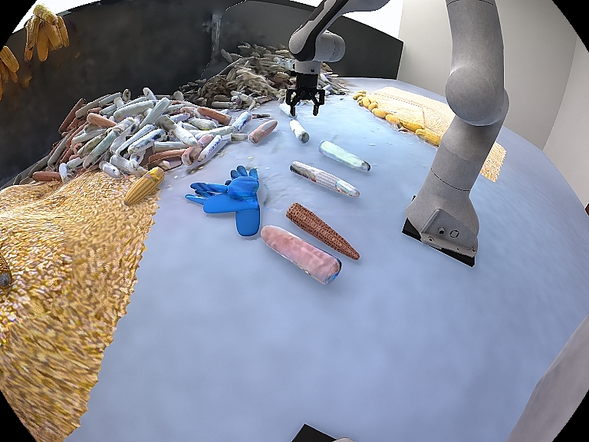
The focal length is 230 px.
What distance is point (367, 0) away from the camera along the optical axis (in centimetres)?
36.2

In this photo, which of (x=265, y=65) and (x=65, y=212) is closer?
(x=65, y=212)

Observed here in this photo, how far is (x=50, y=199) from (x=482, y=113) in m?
1.04

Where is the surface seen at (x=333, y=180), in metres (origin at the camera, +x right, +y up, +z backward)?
(0.099, 0.101, -0.573)

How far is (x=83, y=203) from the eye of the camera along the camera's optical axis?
0.45 metres

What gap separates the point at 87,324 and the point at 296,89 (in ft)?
2.80

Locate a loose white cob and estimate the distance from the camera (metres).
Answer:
[301, 134], 0.789 metres

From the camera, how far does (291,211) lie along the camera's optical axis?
1.588ft

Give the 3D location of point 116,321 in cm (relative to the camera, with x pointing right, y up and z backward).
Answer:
(-30.8, -17.4, -29.5)

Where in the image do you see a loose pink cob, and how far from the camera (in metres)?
[264,131], 0.798 metres

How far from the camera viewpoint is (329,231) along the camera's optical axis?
45.2 cm

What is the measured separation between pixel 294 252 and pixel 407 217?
32.0 centimetres

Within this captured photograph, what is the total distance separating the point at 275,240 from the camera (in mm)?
417

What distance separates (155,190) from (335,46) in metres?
0.65

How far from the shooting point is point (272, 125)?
2.752 feet

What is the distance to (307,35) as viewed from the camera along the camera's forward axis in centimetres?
47.8

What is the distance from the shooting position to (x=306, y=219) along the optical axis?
46.8 cm

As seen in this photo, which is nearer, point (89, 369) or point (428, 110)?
point (89, 369)

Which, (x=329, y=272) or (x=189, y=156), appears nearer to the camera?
(x=329, y=272)
